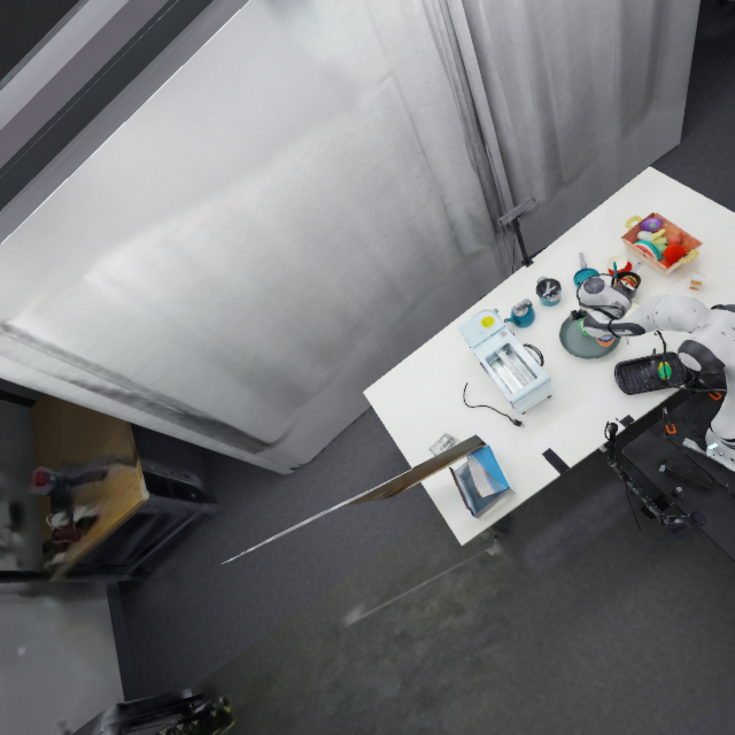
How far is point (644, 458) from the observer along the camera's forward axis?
1.834 metres

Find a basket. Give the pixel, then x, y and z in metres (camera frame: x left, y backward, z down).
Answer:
(696, 242), at (-1.401, -1.941, -0.531)

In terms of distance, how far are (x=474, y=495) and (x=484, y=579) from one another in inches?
34.18

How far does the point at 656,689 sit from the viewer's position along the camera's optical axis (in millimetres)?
2105

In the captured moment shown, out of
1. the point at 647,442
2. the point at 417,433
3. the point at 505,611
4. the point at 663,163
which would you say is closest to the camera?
the point at 647,442

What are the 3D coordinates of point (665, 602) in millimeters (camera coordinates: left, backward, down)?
(-1444, -2209, 1138)

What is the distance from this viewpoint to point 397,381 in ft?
7.845

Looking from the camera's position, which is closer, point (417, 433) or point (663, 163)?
point (417, 433)

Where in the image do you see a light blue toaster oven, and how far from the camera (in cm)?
(486, 345), 204.1 cm

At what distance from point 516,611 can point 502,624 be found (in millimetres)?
101

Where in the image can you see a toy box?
[482, 471]

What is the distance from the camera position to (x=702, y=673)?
2.062m

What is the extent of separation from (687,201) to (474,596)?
7.482 feet

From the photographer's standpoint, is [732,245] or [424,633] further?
[424,633]

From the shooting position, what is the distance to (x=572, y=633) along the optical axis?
231.5 cm

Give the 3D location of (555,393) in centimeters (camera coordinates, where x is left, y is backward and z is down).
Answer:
(-83.8, -203.4, 11.5)

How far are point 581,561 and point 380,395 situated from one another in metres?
1.379

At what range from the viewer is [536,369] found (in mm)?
1906

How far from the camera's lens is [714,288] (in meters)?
1.922

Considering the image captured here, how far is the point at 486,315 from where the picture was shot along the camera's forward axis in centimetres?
209.2
